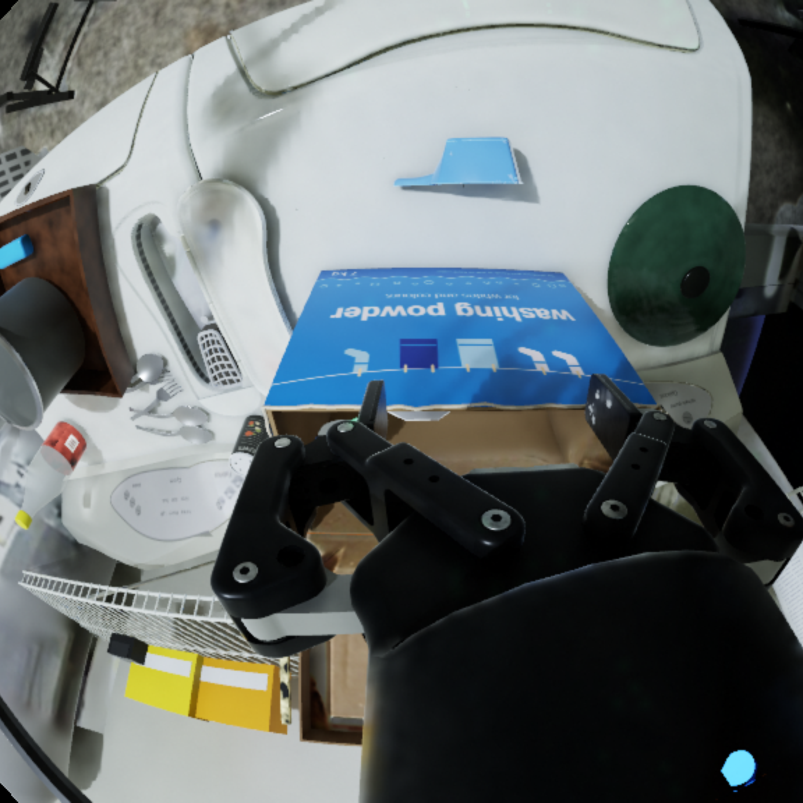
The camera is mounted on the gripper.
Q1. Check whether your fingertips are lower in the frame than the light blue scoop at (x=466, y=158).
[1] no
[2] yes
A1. [2] yes

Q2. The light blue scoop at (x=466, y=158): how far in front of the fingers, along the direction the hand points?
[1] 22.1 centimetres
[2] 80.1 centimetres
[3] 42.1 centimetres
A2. [1] 22.1 centimetres

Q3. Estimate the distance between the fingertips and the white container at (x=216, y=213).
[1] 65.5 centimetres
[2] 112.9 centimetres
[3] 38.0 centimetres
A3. [3] 38.0 centimetres

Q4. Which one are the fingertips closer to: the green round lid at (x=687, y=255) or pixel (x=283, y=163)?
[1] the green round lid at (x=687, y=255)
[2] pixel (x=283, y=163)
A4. [2] pixel (x=283, y=163)

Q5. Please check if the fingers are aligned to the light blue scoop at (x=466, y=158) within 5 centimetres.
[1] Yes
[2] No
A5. [2] No

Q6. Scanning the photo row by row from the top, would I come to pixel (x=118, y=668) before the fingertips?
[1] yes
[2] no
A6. [2] no

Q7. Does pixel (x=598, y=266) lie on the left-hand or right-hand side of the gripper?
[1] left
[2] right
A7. [2] right

